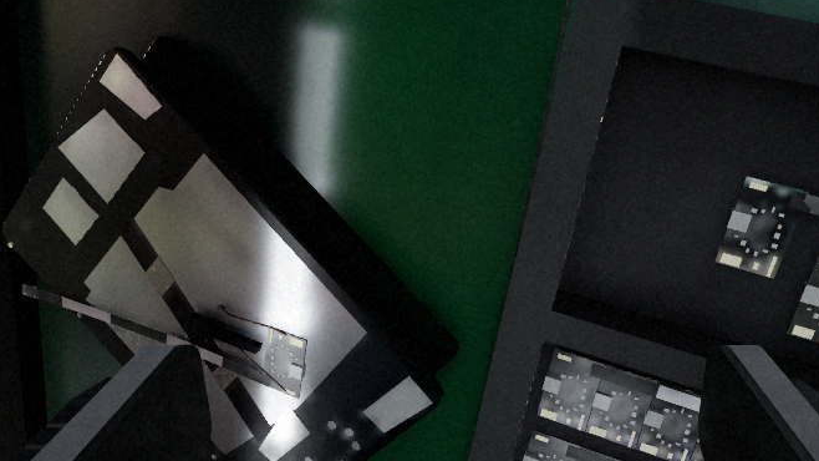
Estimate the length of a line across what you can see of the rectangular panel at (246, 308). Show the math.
Physical size ≈ 23.6 cm
Endpoints: (67, 116), (379, 450)
Size in pixels = √((379 - 67)² + (450 - 116)²) = 457 px
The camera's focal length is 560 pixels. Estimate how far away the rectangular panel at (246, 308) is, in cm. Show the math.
Distance = focal length × physical size / size in pixels = 560 × 23.6 / 457 = 28.9 cm
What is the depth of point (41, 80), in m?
0.333
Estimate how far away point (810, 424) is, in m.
0.073
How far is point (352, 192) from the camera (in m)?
0.294
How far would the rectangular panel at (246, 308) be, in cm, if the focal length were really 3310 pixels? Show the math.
Distance = focal length × physical size / size in pixels = 3310 × 23.6 / 457 = 170.9 cm
